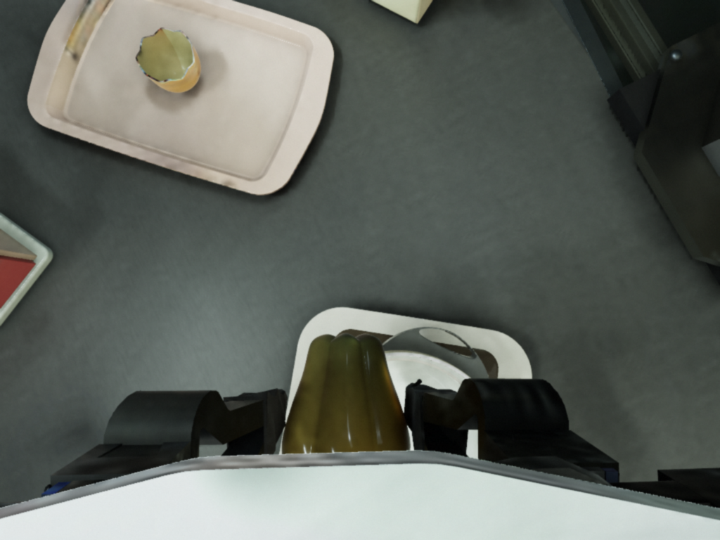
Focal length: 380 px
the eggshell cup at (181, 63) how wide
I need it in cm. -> 4.3 centimeters
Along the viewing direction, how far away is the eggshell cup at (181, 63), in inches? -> 12.2 inches
